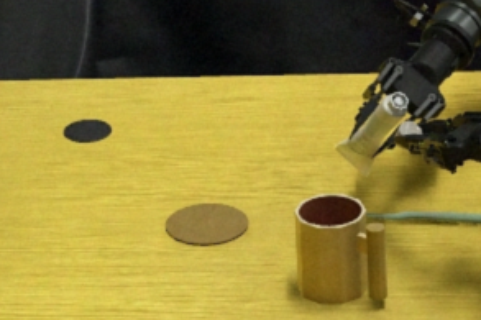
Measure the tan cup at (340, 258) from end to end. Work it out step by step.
True span ≈ 12.9 cm
Edges: (338, 193), (343, 303)
Span in the image = sqrt((343 - 338)^2 + (303 - 193)^2) = 110 px
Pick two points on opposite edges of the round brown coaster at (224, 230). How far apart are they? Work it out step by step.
True span ≈ 9.9 cm
Edges: (166, 224), (247, 224)
Span in the image = 247 - 166 = 81 px
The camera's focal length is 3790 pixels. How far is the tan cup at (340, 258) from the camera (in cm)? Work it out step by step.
Distance = focal length * true span / span in the image = 3790 * 12.9 / 110 = 444.5 cm
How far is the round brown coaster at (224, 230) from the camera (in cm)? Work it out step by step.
Distance = focal length * true span / span in the image = 3790 * 9.9 / 81 = 463.2 cm
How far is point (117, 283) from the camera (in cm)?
448.9
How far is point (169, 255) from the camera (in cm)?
454.2
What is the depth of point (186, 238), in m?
4.569
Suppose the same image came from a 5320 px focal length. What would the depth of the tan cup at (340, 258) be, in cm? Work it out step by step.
Distance = focal length * true span / span in the image = 5320 * 12.9 / 110 = 623.9 cm
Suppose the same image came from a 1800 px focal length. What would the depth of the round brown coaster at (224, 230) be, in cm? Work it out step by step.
Distance = focal length * true span / span in the image = 1800 * 9.9 / 81 = 220.0 cm
